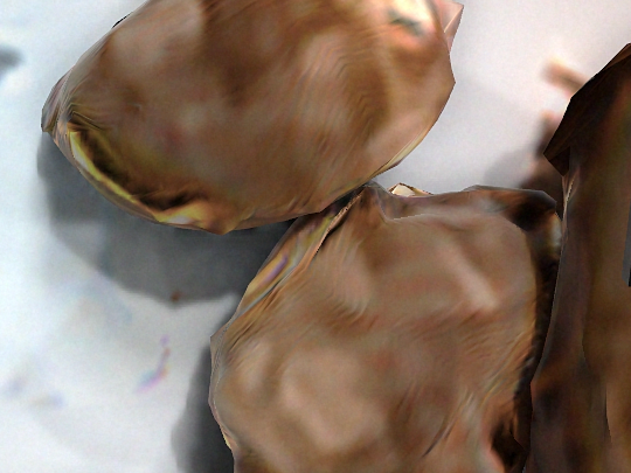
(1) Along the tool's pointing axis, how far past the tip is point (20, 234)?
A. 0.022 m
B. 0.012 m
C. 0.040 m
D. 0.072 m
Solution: D
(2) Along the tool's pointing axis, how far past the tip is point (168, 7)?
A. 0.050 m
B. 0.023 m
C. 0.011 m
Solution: A
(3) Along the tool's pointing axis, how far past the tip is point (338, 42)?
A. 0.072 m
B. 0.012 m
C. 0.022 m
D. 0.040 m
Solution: D
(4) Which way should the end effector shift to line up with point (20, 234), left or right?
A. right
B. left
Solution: B
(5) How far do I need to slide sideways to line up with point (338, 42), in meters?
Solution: Right: 0.008 m
